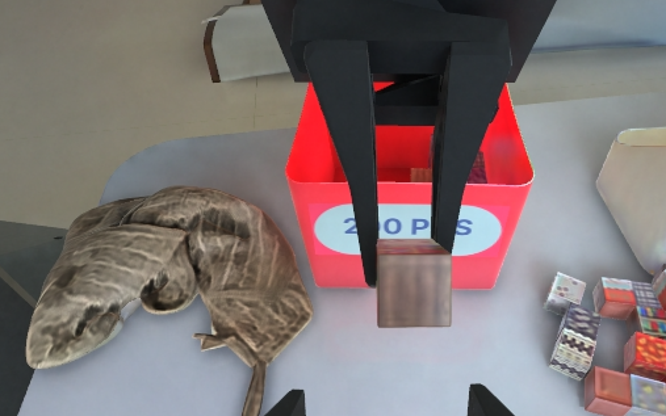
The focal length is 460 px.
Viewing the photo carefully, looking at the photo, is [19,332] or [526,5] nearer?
[526,5]

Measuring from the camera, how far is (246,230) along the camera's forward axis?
36.2cm

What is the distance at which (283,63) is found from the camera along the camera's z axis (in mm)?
1538

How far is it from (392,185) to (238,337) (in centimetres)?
14.5

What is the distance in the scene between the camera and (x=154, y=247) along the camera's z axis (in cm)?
33.5

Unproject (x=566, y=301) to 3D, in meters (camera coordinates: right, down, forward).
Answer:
(0.156, 0.062, 0.290)

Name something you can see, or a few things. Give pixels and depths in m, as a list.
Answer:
- brown striped cloth (210, 227): 0.357 m

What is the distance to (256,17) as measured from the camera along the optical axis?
5.453ft

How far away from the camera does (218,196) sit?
1.174 feet

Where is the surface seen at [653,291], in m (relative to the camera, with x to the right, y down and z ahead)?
(0.216, 0.057, 0.285)

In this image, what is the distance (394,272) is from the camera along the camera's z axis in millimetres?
123

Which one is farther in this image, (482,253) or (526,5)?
(482,253)

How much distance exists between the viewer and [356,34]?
0.479ft

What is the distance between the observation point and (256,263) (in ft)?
1.117

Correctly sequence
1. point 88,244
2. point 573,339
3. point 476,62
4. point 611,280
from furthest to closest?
point 88,244, point 611,280, point 573,339, point 476,62

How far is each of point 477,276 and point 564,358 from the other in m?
0.074

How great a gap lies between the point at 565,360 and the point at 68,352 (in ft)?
1.016

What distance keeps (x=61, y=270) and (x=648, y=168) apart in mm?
414
